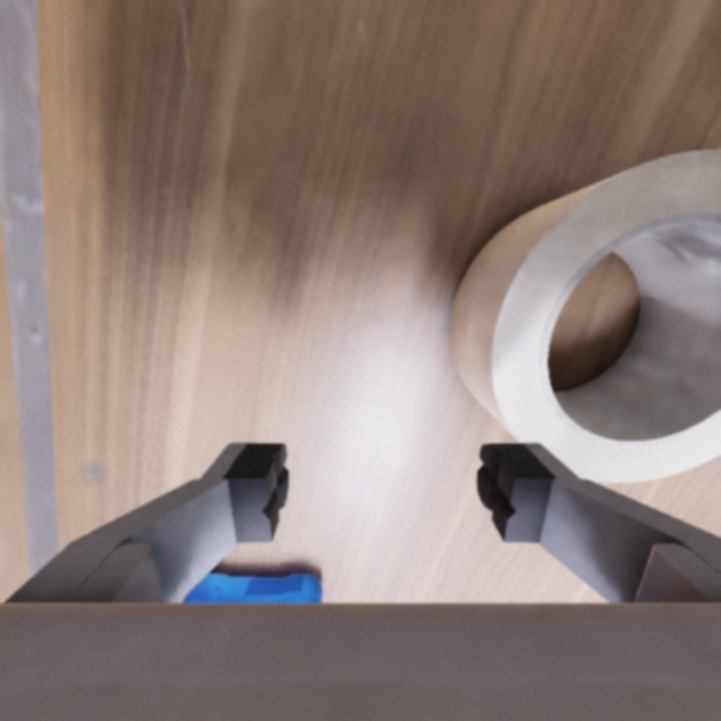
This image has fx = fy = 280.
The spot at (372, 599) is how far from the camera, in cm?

20.0 centimeters

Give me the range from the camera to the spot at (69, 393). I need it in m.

0.157 meters

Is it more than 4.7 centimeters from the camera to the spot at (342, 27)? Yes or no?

Yes

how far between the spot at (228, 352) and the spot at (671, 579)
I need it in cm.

16.3 centimeters

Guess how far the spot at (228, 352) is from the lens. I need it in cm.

15.1 centimeters

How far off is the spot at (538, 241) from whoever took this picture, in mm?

90 millimeters

